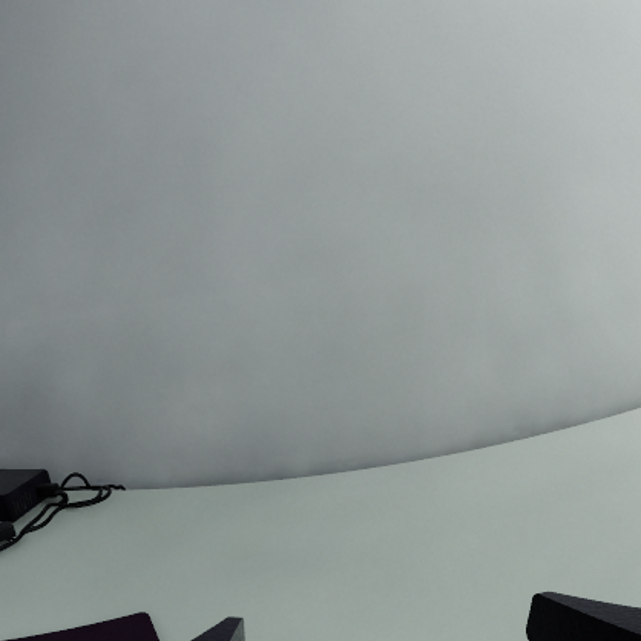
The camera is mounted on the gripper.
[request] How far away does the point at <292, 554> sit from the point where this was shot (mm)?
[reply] about 502 mm
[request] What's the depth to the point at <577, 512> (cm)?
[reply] about 47.1 cm
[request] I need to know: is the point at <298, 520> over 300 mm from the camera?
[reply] yes
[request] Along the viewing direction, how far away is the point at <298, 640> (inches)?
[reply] about 13.7 in
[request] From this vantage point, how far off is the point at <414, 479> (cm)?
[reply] about 67.0 cm
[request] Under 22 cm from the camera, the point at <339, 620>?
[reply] no
